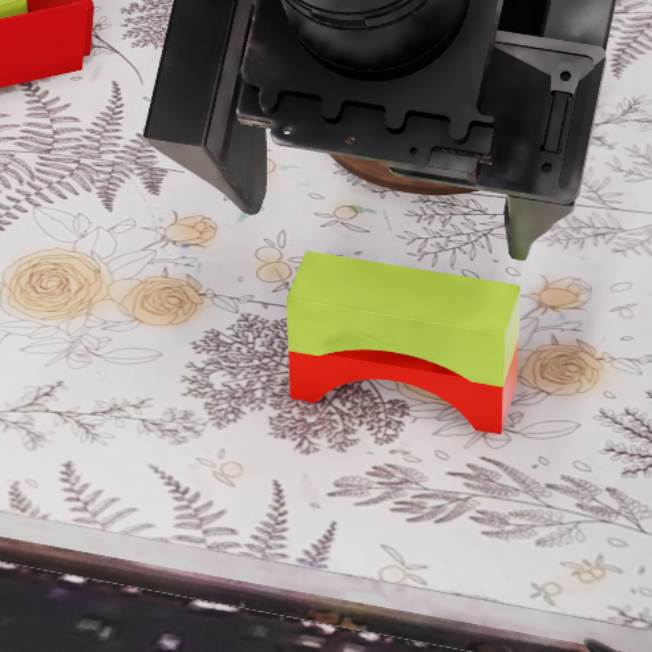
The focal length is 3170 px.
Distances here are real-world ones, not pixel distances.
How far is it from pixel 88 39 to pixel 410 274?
0.22 m

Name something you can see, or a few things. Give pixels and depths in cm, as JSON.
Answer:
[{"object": "green block", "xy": [418, 303], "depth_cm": 107.1}]

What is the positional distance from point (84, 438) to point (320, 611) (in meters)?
0.11

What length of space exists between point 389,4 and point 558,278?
266 millimetres

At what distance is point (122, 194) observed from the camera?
1.19m

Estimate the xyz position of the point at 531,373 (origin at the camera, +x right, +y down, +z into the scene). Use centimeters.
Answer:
(7.2, 1.7, 111.7)

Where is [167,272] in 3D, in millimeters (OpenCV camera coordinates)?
(-58, -19, 1159)

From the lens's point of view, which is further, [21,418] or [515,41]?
[21,418]

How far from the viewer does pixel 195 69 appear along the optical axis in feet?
3.29

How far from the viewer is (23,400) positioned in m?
1.11

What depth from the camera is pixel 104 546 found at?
106.8 centimetres

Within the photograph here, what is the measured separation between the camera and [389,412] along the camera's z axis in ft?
3.62

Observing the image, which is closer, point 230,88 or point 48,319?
point 230,88

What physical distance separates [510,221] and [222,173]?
0.310 ft

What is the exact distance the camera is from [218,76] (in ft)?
3.28

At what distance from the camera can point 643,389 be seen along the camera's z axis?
1110 mm

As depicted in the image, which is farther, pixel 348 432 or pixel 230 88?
pixel 348 432

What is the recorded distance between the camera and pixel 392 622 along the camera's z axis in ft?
3.44
